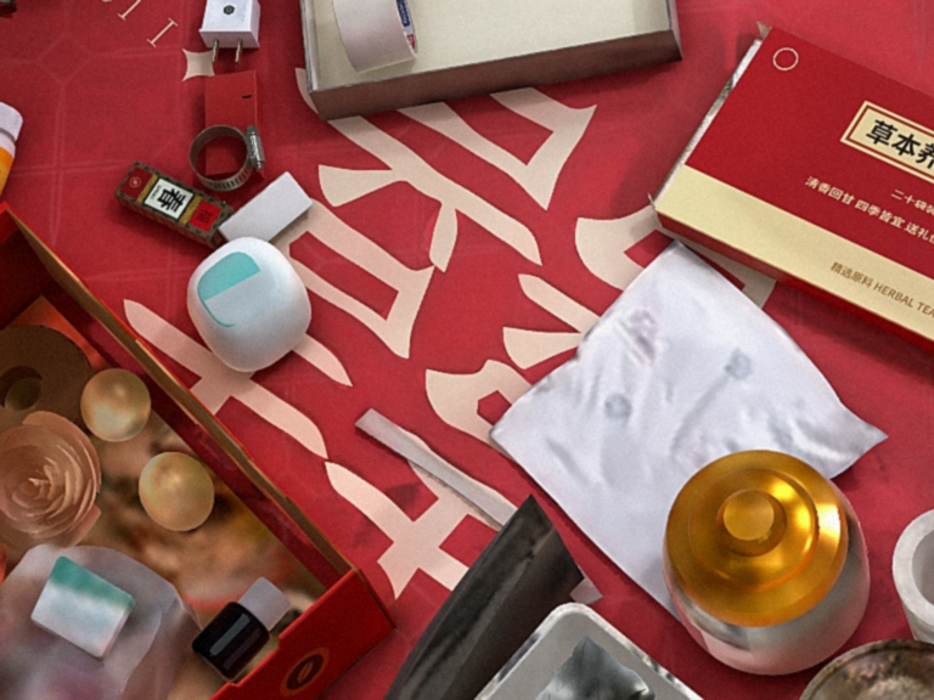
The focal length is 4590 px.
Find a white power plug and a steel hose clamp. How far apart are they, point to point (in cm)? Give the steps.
White power plug: at (218, 26), depth: about 261.9 cm
Steel hose clamp: at (251, 134), depth: about 257.9 cm
Offset across the image: about 6.7 cm
Depth offset = 261.9 - 257.9 = 4.0 cm
Straight-line distance = sqrt(offset across the image^2 + depth offset^2) = sqrt(6.7^2 + 4.0^2) = 7.8 cm
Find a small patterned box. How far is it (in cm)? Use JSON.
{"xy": [191, 202], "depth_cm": 258.5}
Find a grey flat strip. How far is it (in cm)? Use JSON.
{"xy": [473, 492], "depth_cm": 249.5}
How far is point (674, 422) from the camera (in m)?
2.485
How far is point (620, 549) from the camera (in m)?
2.463
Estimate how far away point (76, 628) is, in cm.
242.5
